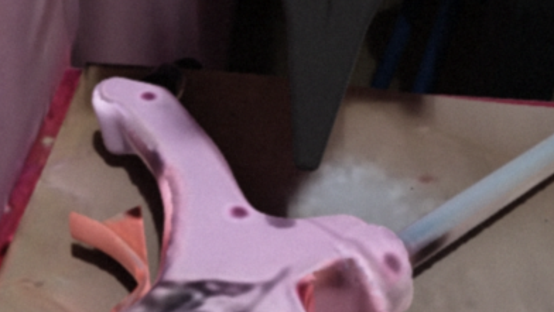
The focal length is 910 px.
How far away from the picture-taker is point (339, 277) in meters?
0.210

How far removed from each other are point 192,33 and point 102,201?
1.987 ft

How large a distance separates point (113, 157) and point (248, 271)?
0.300 feet

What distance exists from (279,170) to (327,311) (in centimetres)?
7.5

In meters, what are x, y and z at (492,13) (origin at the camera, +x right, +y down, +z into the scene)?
(0.182, -0.121, 0.769)

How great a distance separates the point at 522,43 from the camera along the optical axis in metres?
0.721

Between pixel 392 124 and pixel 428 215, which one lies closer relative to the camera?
pixel 428 215

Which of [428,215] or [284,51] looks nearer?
[428,215]

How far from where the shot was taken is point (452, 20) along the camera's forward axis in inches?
45.94

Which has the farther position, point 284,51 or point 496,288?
point 284,51

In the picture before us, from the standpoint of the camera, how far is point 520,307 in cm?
24.5

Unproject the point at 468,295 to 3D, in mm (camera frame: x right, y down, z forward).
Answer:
(52, 38, 247)

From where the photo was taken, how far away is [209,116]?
304 millimetres

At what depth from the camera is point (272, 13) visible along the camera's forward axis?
1937 millimetres

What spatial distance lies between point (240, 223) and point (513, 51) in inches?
21.74

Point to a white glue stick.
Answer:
(468,213)

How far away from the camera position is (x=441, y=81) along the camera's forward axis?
1773 mm

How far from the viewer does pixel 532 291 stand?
0.250 m
